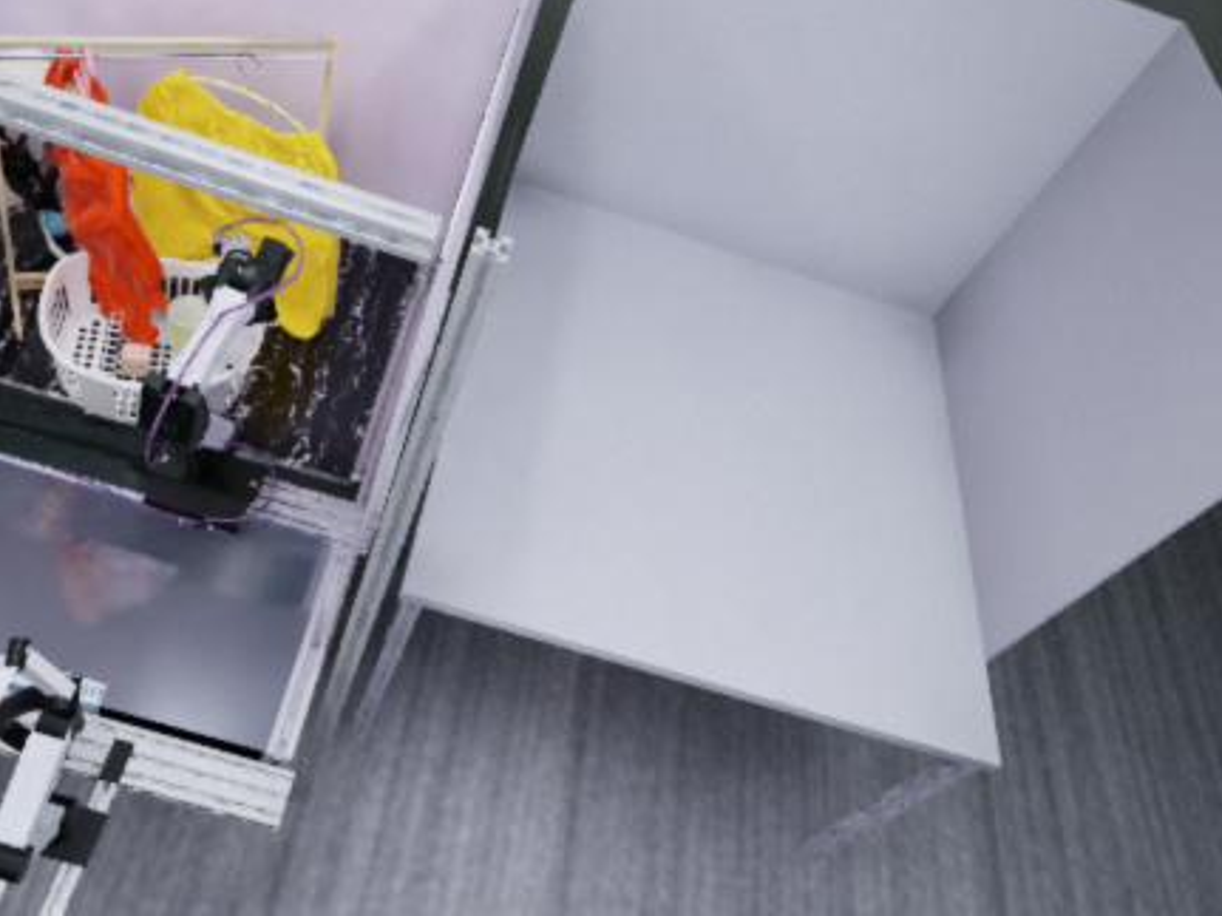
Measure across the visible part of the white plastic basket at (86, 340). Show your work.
True size ≈ 32.9 cm
Edges: (55, 263), (120, 422)
Size in pixels = √((120 - 55)² + (422 - 263)²) = 172 px
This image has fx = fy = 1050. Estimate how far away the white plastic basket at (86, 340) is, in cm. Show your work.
Depth = focal length × true size / size in pixels = 1050 × 32.9 / 172 = 200.8 cm
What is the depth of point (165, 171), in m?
1.09
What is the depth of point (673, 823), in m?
2.61
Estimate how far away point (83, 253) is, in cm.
203.8
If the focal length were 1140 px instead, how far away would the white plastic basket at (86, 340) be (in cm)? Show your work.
Depth = focal length × true size / size in pixels = 1140 × 32.9 / 172 = 218.1 cm
